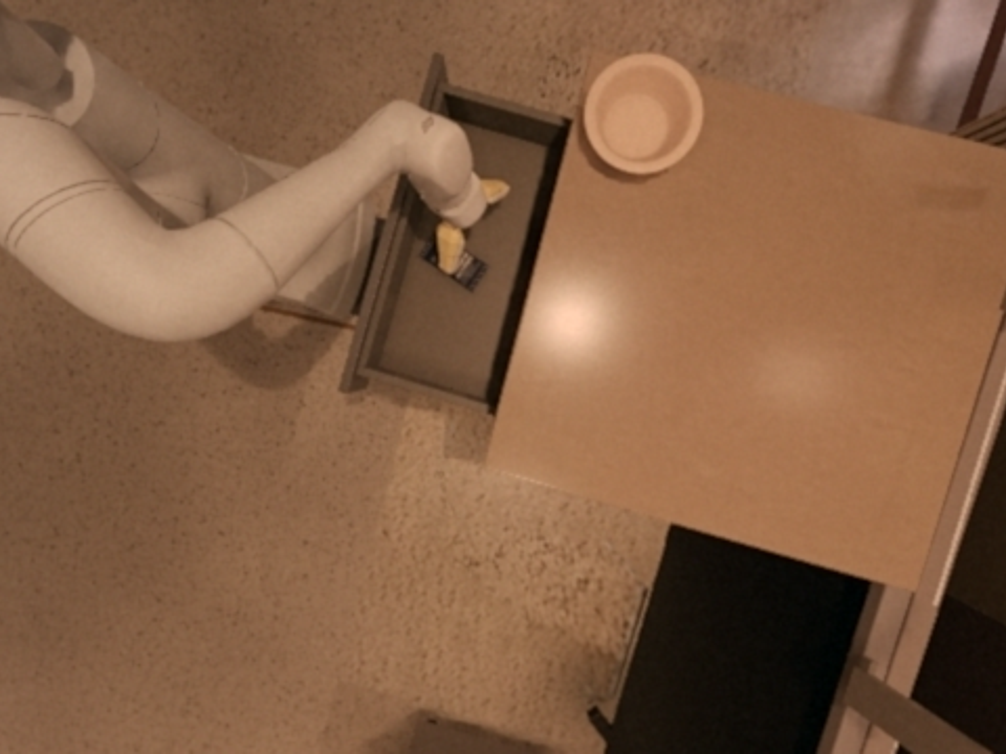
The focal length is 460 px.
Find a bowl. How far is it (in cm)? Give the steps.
Pixel: (646, 130)
Edges: (643, 54), (643, 173)
Size in pixels = 173 - 54 = 119 px
Actual size ~ 15.9 cm
Depth = focal length * actual size / size in pixels = 460 * 15.9 / 119 = 61.5 cm
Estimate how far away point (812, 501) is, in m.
0.68
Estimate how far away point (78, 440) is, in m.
1.65
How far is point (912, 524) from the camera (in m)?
0.68
